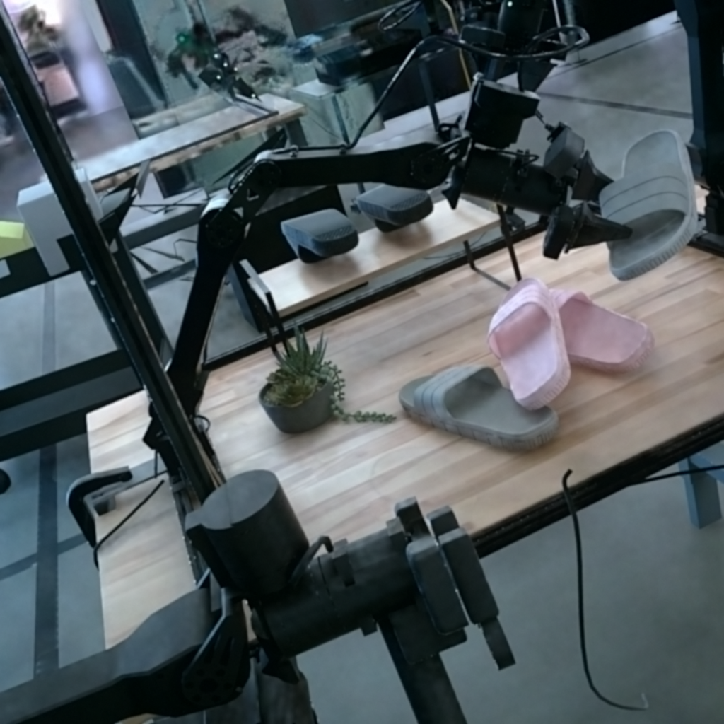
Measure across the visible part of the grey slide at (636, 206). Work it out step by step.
Real size ≈ 10.4 cm
Edge pixels: (601, 211), (695, 198)
Apparent size = √((695 - 601)² + (211 - 198)²) = 95 px
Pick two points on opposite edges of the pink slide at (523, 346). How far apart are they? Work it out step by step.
Real size ≈ 9.3 cm
Edge pixels: (499, 359), (562, 327)
Apparent size = √((562 - 499)² + (359 - 327)²) = 71 px
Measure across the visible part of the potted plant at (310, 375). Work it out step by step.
Real size ≈ 14.7 cm
Edge pixels: (283, 432), (327, 342)
Apparent size = √((327 - 283)² + (432 - 342)²) = 100 px
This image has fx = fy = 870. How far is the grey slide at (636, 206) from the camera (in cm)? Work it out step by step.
Depth = focal length · real size / apparent size = 870 · 10.4 / 95 = 95.2 cm
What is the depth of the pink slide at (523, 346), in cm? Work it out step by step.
Depth = focal length · real size / apparent size = 870 · 9.3 / 71 = 114.0 cm
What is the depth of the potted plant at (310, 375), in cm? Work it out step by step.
Depth = focal length · real size / apparent size = 870 · 14.7 / 100 = 127.9 cm
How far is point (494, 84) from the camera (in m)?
0.992
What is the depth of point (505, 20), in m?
1.196
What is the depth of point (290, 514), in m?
0.570
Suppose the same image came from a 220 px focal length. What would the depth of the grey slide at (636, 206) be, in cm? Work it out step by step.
Depth = focal length · real size / apparent size = 220 · 10.4 / 95 = 24.1 cm
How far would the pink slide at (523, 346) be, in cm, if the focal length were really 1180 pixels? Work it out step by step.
Depth = focal length · real size / apparent size = 1180 · 9.3 / 71 = 154.6 cm
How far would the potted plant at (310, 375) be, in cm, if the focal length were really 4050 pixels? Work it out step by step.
Depth = focal length · real size / apparent size = 4050 · 14.7 / 100 = 595.4 cm
